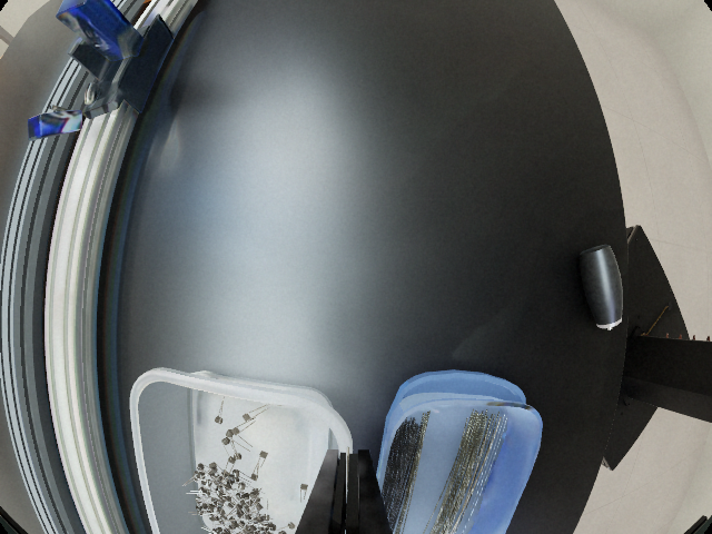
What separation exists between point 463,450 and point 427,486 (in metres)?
0.032

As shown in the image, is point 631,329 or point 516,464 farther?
point 631,329

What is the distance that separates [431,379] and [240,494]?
0.133 meters

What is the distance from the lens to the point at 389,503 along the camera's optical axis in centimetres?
13.7

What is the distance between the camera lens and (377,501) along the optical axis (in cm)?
6.0

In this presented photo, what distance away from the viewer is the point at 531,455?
4.58 inches

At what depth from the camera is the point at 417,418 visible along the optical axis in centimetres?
14.6

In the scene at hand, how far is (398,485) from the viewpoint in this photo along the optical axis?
0.447 ft

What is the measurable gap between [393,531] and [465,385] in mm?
105

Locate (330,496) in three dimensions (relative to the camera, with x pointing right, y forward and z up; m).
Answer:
(-0.006, 0.062, -0.059)

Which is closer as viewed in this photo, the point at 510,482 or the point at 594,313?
the point at 510,482

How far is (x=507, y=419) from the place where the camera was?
143 millimetres

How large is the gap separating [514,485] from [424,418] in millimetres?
68

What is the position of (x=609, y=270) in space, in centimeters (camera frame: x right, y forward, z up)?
(14.7, 13.3, -0.2)

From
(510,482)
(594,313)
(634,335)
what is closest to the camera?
(510,482)

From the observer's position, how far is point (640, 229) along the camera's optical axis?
0.619 metres

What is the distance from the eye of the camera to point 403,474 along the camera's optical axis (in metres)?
0.139

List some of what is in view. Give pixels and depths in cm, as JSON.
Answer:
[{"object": "blue container", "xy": [485, 518], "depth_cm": 12.7}, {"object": "black barrel-shaped cylinder", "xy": [607, 308], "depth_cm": 13.4}]
